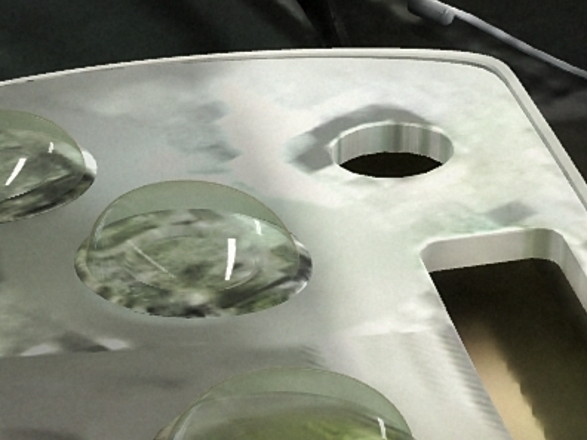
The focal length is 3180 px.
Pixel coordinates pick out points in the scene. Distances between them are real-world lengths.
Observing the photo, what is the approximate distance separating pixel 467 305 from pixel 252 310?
0.070 meters

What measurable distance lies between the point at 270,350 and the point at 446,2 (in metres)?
0.777

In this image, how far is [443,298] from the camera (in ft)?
2.004

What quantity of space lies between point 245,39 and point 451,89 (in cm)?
66.0

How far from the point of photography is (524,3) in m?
1.297

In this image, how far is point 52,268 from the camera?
22.32 inches

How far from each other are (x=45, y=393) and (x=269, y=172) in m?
0.089

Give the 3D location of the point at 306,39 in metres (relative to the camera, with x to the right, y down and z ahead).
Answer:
(0.005, -0.072, 1.276)

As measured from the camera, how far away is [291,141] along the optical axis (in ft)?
1.999

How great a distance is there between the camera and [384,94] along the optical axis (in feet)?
2.055

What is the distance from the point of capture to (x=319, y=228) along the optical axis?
57.7cm

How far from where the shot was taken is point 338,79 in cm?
63.3

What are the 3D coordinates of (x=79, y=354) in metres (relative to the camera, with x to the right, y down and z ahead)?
(-0.036, 0.023, 0.538)

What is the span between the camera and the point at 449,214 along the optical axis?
58.1 cm

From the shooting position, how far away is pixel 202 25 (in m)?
1.298

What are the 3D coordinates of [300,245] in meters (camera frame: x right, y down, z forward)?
(0.001, 0.005, 0.570)
